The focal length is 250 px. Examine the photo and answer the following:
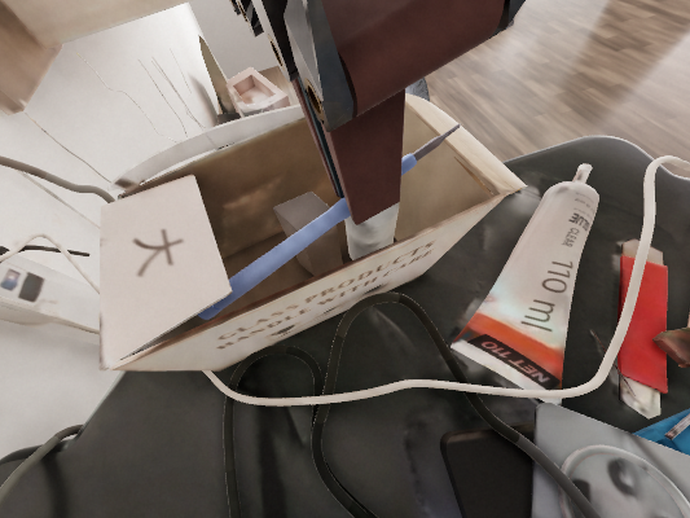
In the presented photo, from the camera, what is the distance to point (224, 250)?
221mm

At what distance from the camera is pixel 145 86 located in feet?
2.075

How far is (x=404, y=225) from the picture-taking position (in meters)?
0.205

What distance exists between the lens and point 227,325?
103 millimetres

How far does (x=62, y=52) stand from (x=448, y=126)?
0.649 m

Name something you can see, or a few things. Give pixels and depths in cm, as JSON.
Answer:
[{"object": "white glue tube", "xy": [517, 312], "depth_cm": 18.5}, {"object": "white charging cable", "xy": [640, 266], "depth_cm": 15.1}, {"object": "light purple-blue screwdriver", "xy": [339, 214], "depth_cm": 11.0}]

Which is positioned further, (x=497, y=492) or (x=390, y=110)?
(x=497, y=492)

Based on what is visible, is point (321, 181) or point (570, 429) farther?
point (321, 181)

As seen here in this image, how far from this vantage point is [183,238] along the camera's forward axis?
0.114 m

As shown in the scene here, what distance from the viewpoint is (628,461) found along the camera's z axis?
146mm

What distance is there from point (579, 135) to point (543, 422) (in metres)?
1.648

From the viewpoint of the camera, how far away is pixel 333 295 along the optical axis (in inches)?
5.17

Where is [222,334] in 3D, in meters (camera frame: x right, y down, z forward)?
(-0.057, 0.034, 0.110)

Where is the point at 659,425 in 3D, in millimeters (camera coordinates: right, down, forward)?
(170, 91, 160)

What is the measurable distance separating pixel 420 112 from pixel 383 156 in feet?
0.306

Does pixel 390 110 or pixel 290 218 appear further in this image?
pixel 290 218

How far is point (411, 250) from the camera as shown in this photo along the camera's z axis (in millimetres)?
123

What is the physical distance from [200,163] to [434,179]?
0.136 m
